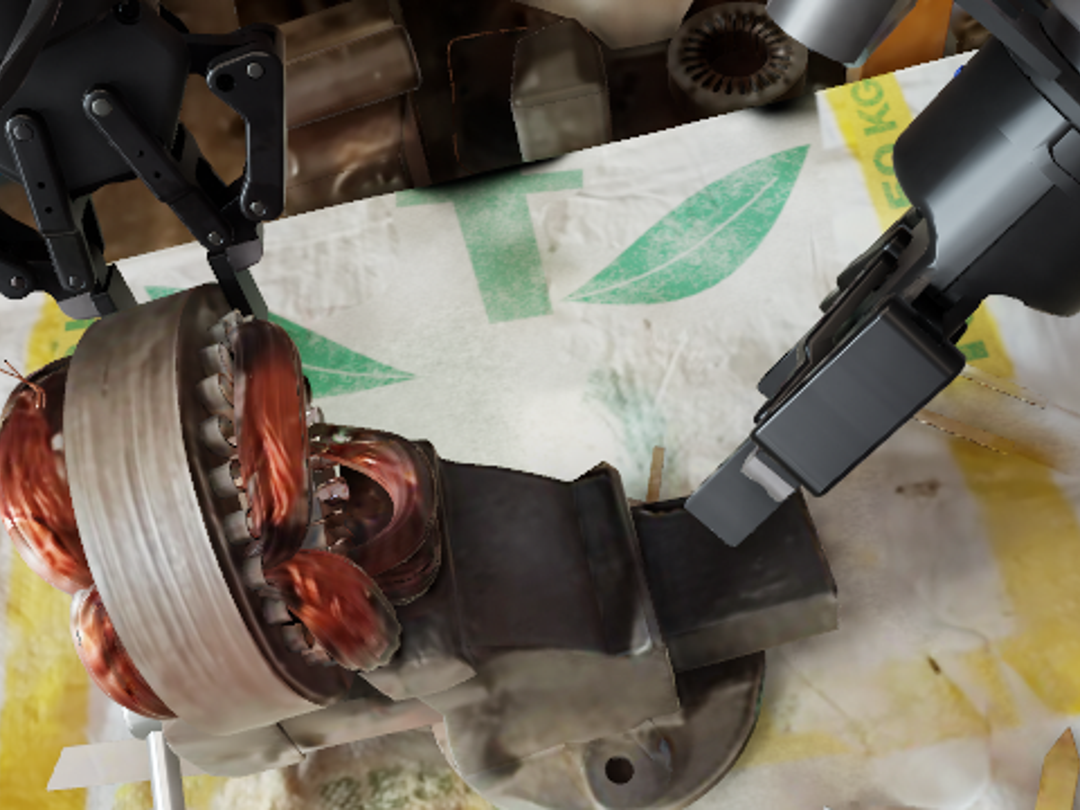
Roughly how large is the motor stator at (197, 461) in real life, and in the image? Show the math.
Physical size ≈ 14.8 cm
Opposite edges: (112, 312), (336, 704)
Apparent size = √((336 - 112)² + (704 - 312)²) = 451 px
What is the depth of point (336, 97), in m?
0.781
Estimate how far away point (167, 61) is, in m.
0.384
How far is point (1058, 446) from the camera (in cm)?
62.9
